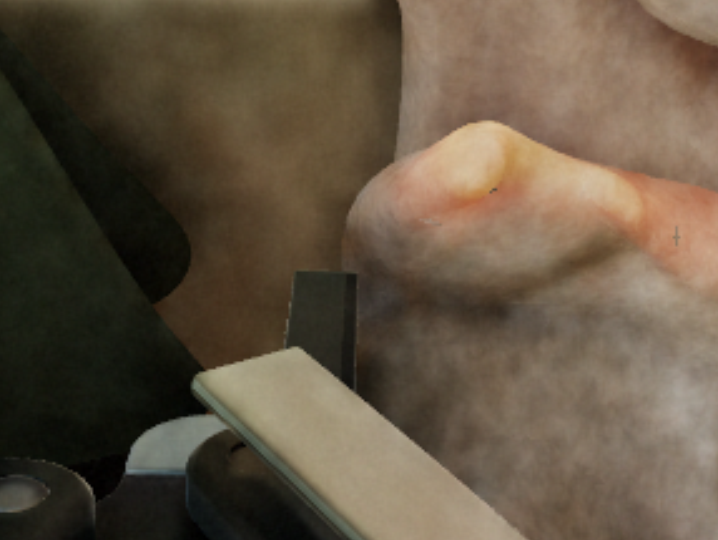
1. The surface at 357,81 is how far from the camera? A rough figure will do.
That's 19 centimeters.
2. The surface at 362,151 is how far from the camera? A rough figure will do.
That's 19 centimeters.
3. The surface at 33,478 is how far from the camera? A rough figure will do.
That's 11 centimeters.
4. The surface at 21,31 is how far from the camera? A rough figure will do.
That's 18 centimeters.
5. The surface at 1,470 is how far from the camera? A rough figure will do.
That's 11 centimeters.
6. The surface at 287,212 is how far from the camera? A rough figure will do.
That's 19 centimeters.
